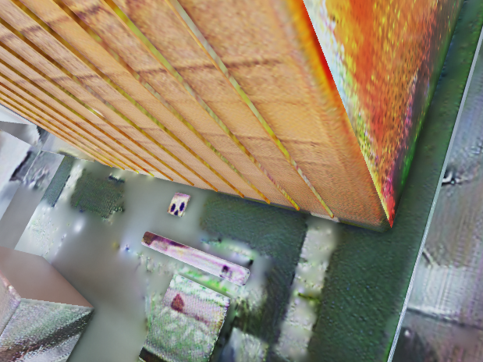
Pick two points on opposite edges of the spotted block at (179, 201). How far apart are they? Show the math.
Real span ≈ 4.0 cm
Opposite edges: (174, 214), (183, 193)
Apparent span = √((183 - 174)² + (214 - 193)²) = 23 px
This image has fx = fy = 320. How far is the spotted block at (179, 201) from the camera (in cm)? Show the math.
Distance from the camera = focal length · real span / apparent span = 320 · 4.0 / 23 = 55.7 cm
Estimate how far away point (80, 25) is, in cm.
22.3
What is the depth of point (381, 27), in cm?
23.1
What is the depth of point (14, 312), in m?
0.470
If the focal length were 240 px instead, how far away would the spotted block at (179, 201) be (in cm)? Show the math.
Distance from the camera = focal length · real span / apparent span = 240 · 4.0 / 23 = 41.7 cm
